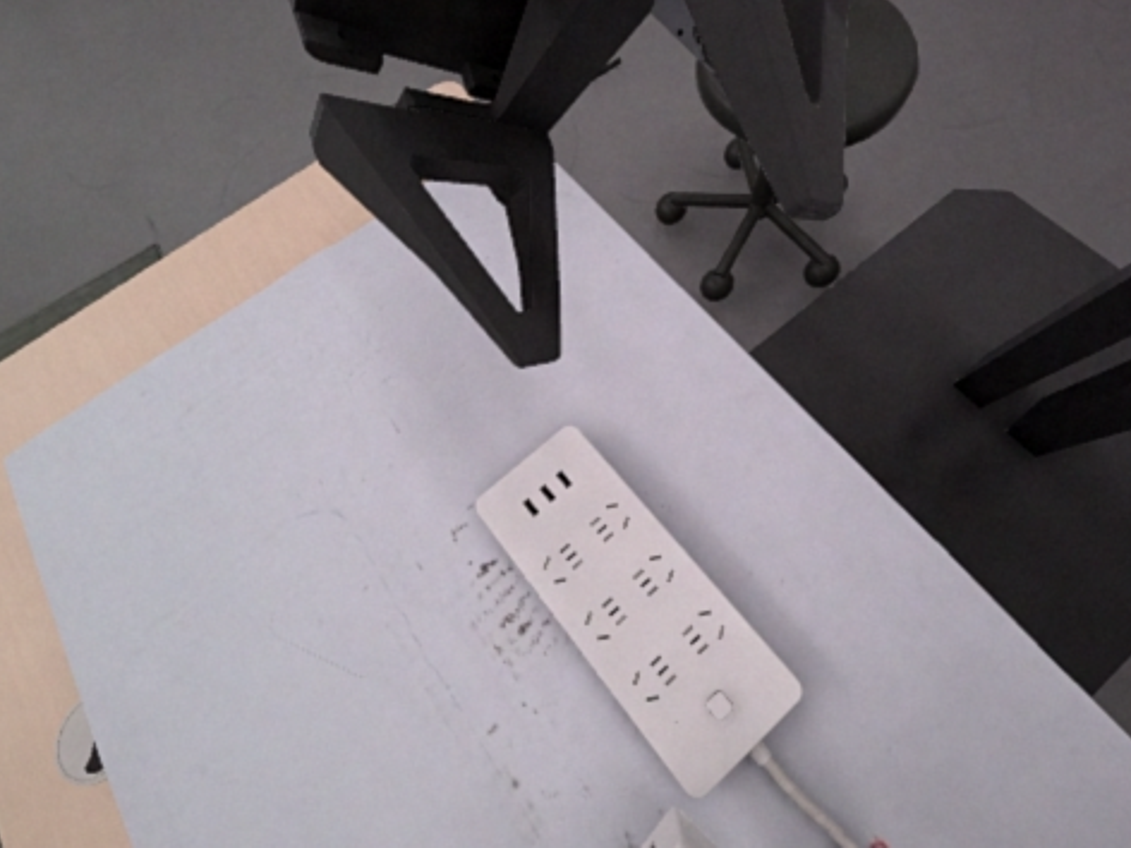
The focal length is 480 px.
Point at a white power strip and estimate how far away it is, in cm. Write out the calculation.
Location: (720, 669)
Endpoints: (522, 461), (764, 763)
Span in pixels = √((764 - 522)² + (763 - 461)²) = 387 px
True span ≈ 22.7 cm
Depth = focal length · true span / span in pixels = 480 · 22.7 / 387 = 28.2 cm
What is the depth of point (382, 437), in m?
0.365
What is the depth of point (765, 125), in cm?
6.5
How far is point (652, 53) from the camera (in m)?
1.303
